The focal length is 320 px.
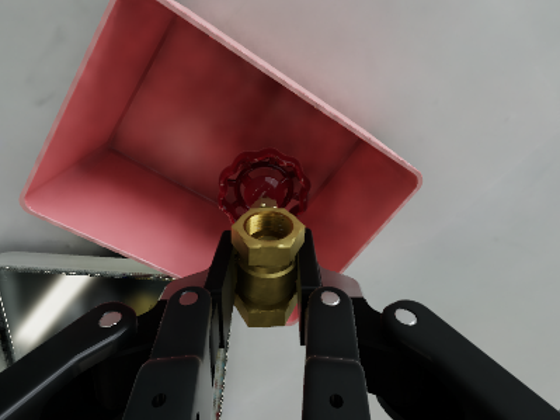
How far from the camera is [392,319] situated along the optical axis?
0.284 ft

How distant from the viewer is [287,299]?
127 mm

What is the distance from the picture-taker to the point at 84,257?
224mm

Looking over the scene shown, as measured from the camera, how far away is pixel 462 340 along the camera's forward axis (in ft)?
0.27

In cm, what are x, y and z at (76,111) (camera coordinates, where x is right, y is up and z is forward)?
(-8.1, 4.1, 12.0)

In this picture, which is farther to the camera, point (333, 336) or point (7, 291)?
point (7, 291)

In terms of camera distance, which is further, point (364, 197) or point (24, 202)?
point (364, 197)

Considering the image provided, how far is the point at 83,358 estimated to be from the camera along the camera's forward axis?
0.08m

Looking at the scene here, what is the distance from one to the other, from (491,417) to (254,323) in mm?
75

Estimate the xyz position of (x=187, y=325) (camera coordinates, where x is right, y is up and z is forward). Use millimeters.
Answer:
(-23, -25, 85)

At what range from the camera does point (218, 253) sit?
0.12 metres

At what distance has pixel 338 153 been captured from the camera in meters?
0.20

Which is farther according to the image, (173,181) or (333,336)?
(173,181)

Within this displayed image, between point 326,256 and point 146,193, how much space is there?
0.10m

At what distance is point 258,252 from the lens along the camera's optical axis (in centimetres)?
10.7

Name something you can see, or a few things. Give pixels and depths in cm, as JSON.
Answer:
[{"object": "brass valve", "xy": [270, 228], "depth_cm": 12.7}]

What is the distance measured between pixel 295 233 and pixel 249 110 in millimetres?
96

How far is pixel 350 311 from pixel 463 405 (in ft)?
0.09
